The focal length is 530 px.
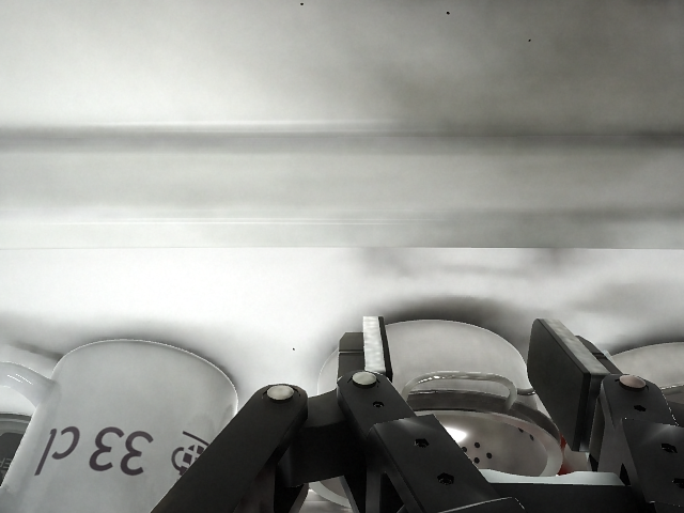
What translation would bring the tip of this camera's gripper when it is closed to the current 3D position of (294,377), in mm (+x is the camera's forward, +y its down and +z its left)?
(71, 27, 57)

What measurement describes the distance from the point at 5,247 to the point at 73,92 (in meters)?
0.042

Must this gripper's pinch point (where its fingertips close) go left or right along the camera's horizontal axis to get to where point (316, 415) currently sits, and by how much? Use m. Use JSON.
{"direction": "left", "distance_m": 0.041}

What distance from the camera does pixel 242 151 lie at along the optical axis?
0.139 m

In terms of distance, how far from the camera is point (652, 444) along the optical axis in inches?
3.57

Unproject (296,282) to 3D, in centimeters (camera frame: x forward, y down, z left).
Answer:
(19.1, 0.9, 1.6)

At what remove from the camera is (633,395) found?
4.50 inches

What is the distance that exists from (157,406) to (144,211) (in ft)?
0.334

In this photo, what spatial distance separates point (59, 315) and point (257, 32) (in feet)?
0.476

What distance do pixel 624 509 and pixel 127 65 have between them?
0.454ft

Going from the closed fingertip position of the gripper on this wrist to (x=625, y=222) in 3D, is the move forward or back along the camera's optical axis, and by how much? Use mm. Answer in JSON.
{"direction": "back", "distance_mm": 40}

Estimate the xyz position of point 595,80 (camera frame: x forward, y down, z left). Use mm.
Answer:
(131, -43, -63)

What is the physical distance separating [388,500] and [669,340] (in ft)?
0.565

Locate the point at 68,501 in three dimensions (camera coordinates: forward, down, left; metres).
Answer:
(0.170, 0.079, 0.088)

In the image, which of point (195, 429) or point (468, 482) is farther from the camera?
point (195, 429)

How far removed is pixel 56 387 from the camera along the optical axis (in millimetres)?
206

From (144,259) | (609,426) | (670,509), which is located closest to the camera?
(670,509)

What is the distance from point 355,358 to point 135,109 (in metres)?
0.087

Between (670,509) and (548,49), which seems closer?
(670,509)

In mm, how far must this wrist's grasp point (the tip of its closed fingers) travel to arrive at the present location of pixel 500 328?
51

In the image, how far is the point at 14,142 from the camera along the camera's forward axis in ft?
0.466

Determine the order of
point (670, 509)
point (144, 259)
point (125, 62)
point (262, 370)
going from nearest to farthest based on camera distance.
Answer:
1. point (670, 509)
2. point (125, 62)
3. point (144, 259)
4. point (262, 370)

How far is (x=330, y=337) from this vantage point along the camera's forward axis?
215 millimetres

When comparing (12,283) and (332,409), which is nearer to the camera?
(332,409)

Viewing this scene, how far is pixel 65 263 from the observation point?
0.608 feet

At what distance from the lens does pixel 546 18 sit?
0.120 metres

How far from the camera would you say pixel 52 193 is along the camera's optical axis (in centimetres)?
12.8
